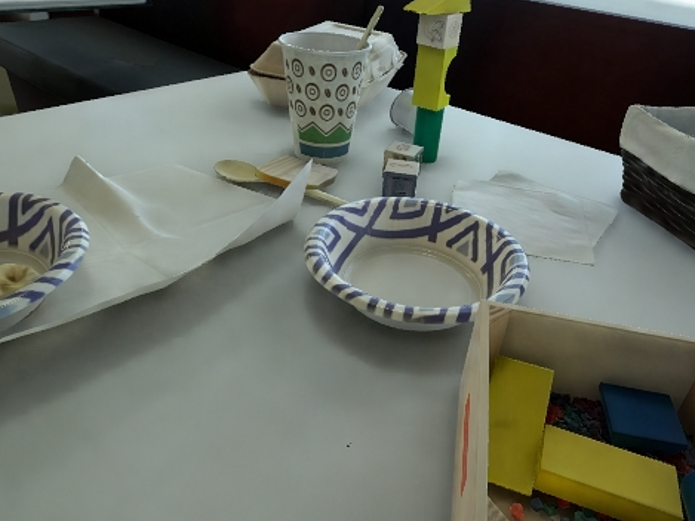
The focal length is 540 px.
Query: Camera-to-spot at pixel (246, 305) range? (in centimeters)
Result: ~35.9 cm
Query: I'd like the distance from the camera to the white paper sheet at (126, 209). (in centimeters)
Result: ~43.3 cm
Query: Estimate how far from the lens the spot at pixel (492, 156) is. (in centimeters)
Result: ~60.3 cm
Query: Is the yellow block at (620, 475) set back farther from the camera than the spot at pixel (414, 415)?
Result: nope
